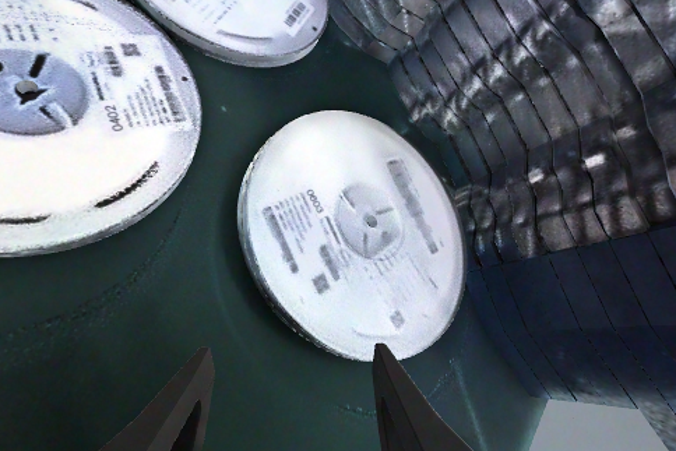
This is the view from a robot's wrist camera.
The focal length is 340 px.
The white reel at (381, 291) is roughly 17.2 centimeters across.
